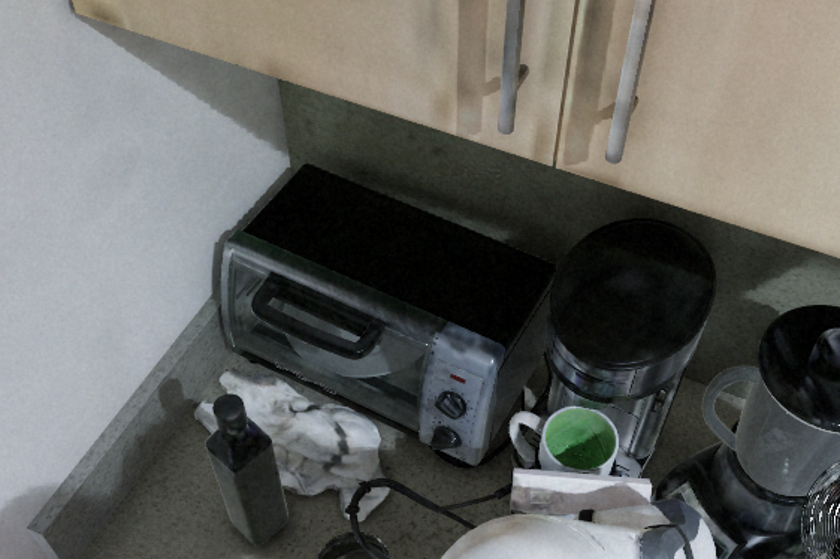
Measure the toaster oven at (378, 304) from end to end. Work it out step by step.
Real span: about 41.8 cm
Edge pixels: (230, 237), (532, 373)
Apparent span = sqrt((532 - 230)^2 + (373 - 237)^2) = 331 px
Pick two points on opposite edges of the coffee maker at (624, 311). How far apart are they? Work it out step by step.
Real span: about 23.2 cm
Edge pixels: (586, 407), (662, 219)
Apparent span = sqrt((662 - 586)^2 + (407 - 219)^2) = 203 px
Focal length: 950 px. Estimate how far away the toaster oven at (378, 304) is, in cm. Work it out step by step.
Distance = focal length * real span / apparent span = 950 * 41.8 / 331 = 120.0 cm
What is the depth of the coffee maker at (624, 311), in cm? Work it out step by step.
Distance = focal length * real span / apparent span = 950 * 23.2 / 203 = 108.6 cm
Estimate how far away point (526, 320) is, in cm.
114.8
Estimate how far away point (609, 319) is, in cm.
99.4
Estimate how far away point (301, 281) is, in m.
1.154
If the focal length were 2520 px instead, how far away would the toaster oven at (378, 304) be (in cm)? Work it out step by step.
Distance = focal length * real span / apparent span = 2520 * 41.8 / 331 = 318.2 cm
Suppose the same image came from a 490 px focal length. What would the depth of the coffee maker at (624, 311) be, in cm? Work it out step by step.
Distance = focal length * real span / apparent span = 490 * 23.2 / 203 = 56.0 cm
